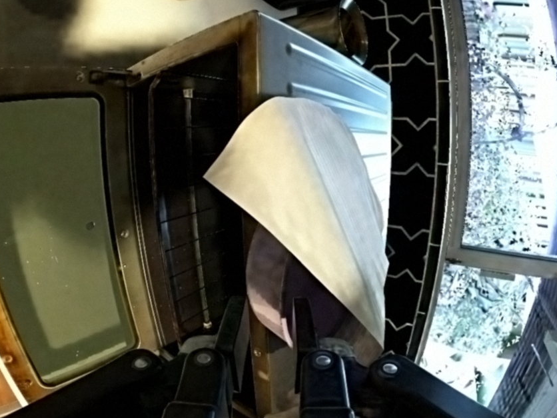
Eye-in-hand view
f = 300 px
> Figure out if the end effector must move up or down in its own image frame to point at point [163, 92].
up
> tcp to point [301, 285] along the approach axis, how far
A rough figure will do.
4 inches
> L/R offset to point [112, 221] from the tips? A rough figure will do.
left: 7 inches
> How far to the left or right of where the gripper is pointing is point [163, 92]? A rough figure will do.
left: 5 inches
> Can you confirm the jaws are lined up with point [301, 285] to within 0.93 inches?
no
